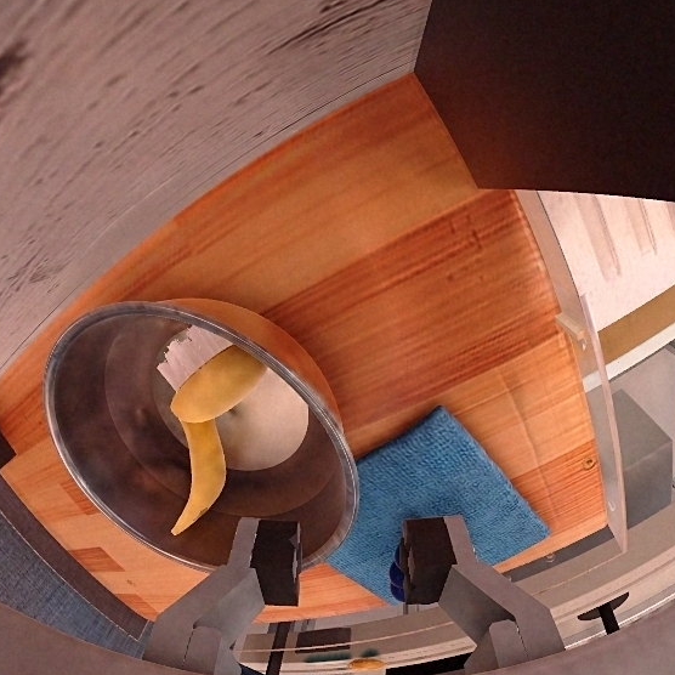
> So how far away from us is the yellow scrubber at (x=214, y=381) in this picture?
10.7 centimeters
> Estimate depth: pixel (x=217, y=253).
13.3 centimeters
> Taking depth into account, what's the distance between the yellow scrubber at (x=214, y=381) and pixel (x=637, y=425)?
53.3 centimeters
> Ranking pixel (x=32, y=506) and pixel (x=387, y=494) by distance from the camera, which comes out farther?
pixel (x=32, y=506)
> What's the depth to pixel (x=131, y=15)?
2.6 centimeters
